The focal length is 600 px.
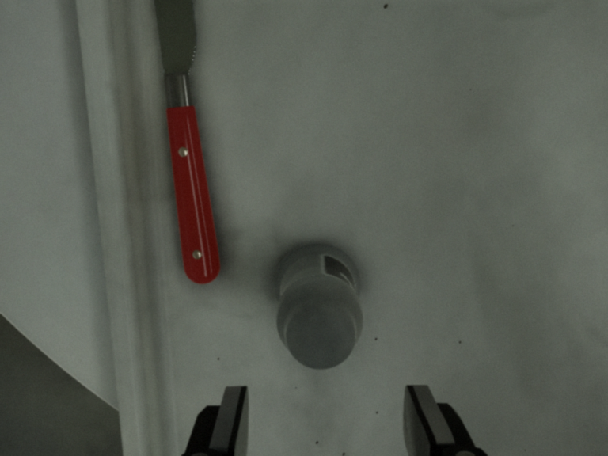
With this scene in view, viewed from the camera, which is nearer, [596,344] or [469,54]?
[469,54]

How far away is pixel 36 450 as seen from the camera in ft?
3.765

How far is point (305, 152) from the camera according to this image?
0.292 metres

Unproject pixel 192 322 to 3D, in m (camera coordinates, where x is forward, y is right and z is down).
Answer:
(0.312, -0.058, 0.049)

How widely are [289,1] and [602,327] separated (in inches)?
8.95

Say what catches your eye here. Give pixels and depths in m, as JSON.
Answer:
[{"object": "red handled utensil", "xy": [203, 268], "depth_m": 0.293}, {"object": "grey pepper shaker", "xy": [329, 328], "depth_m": 0.236}]

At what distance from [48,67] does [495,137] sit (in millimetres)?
218

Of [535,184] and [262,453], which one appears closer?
[535,184]

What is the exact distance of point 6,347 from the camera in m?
1.100

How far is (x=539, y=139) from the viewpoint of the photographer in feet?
0.953

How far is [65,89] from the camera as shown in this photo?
291mm

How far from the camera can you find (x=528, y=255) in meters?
0.303

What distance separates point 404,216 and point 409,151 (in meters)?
0.032

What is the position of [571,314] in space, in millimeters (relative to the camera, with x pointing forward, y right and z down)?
(310, 139, 45)

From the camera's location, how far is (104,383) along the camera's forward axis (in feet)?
1.068

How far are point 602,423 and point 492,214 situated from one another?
134 mm

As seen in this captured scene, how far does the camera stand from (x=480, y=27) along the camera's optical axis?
0.279 meters
